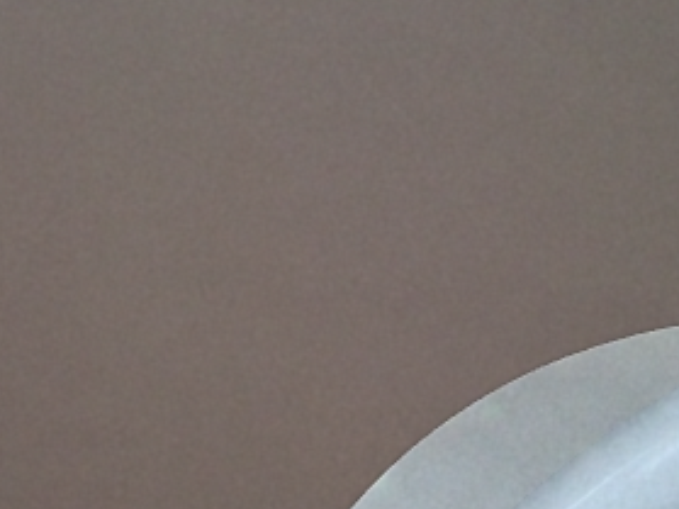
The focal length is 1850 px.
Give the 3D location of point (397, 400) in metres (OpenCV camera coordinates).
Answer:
(0.012, 0.031, 0.388)

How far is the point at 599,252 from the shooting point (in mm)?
362

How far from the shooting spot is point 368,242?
1.228 ft

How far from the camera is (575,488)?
0.254 ft

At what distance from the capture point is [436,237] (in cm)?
37.0

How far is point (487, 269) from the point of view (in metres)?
0.370

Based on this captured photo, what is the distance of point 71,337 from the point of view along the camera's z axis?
0.403 meters

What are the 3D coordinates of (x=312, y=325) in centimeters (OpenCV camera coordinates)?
(-0.6, 1.5, 38.6)

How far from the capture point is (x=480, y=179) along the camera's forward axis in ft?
1.189

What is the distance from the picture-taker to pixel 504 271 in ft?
1.211

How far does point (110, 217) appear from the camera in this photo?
1.273 ft
